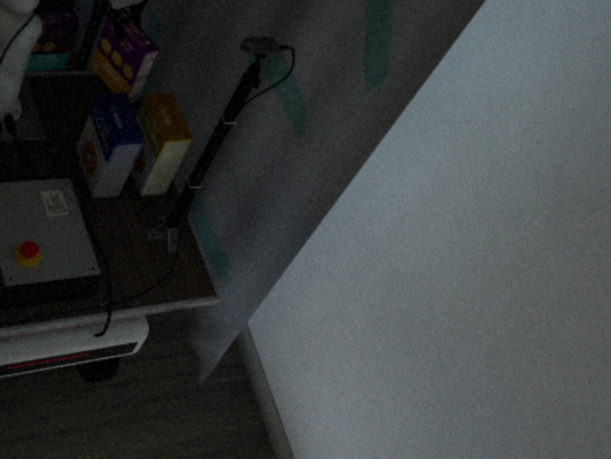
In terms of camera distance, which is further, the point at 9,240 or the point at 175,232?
the point at 175,232

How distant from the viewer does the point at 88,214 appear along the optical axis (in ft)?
6.967

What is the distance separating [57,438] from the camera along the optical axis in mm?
2215

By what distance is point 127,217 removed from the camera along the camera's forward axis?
85.16 inches

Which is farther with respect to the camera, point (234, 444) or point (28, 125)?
point (234, 444)

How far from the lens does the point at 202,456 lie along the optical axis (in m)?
2.340

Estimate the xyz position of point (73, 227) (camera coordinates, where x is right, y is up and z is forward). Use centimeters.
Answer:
(-49.5, 0.4, 198.7)

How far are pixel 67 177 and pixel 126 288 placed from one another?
0.912ft

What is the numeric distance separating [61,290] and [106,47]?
0.633 m

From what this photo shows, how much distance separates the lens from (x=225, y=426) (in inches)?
95.01

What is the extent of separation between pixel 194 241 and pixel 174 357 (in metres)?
0.417

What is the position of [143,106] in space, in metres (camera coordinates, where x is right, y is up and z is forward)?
(-0.372, 0.283, 2.137)

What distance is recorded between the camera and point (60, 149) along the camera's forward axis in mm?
2193

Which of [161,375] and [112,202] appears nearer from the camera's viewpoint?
[112,202]

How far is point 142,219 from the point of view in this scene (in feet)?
7.142

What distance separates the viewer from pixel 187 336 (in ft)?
8.265

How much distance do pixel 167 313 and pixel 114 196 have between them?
1.557 ft
